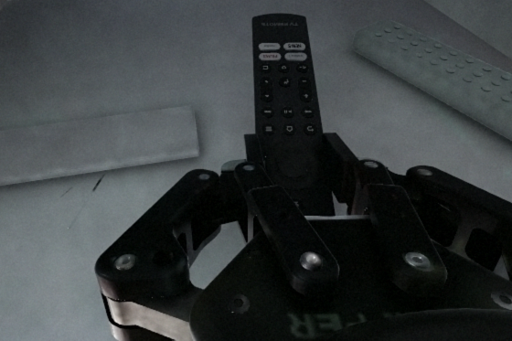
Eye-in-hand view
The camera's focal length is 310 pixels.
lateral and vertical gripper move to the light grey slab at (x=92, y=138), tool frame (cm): 13.1 left, then 1.3 down
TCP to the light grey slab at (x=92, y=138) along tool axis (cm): 4.6
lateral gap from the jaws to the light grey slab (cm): 13.1 left
